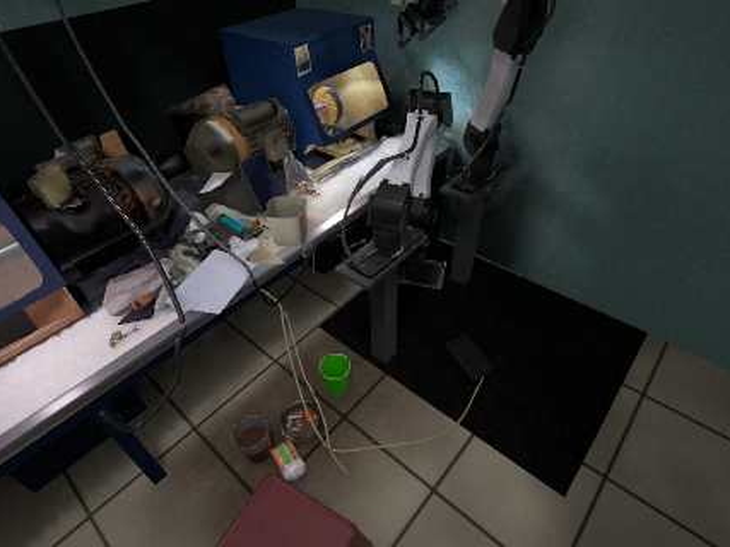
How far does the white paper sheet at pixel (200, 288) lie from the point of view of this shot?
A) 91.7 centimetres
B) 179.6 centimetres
A) 91.7 centimetres
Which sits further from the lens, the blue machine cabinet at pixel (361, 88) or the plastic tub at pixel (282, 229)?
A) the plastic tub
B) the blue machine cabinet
B) the blue machine cabinet
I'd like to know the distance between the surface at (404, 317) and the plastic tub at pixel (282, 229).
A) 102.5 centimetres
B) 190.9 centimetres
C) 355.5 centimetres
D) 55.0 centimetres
D) 55.0 centimetres
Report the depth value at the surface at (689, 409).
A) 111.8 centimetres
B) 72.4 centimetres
A) 111.8 centimetres
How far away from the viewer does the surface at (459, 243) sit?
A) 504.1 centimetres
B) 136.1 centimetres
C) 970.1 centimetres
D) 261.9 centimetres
B) 136.1 centimetres
